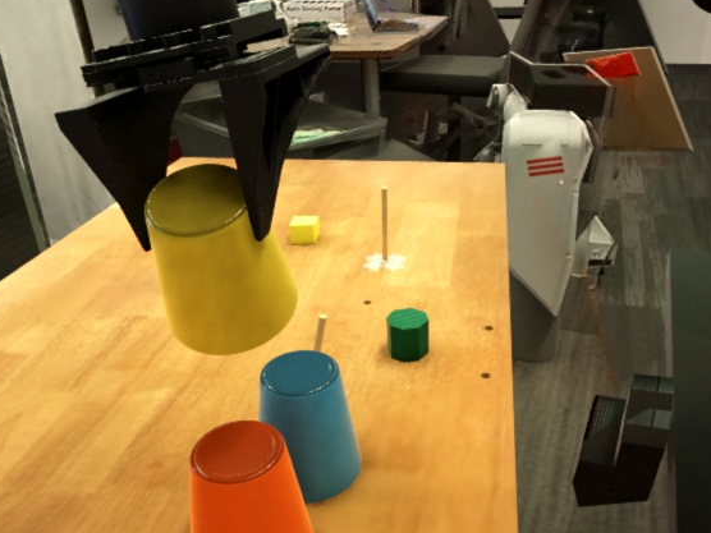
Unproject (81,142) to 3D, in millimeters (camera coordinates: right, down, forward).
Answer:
(-136, -62, 331)

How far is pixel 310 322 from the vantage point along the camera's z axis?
26.38 inches

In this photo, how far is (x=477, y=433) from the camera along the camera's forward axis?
1.657ft

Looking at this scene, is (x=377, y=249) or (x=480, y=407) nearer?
(x=480, y=407)

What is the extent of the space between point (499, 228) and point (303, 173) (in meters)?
0.393

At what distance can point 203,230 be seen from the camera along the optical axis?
1.023 feet

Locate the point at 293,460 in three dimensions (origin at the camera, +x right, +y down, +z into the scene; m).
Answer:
(-0.041, 0.130, 0.439)

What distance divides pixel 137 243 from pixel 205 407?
0.393 m

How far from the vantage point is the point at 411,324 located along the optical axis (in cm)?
58.8

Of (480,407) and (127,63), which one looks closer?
(127,63)

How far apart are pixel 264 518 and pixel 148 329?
35.4 cm

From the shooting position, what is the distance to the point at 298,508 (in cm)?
39.2

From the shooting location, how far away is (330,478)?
1.470 feet

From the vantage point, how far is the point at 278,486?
37.1 centimetres

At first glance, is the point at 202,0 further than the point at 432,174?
No

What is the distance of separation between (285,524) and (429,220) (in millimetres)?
582

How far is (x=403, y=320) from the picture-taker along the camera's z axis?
1.952 feet
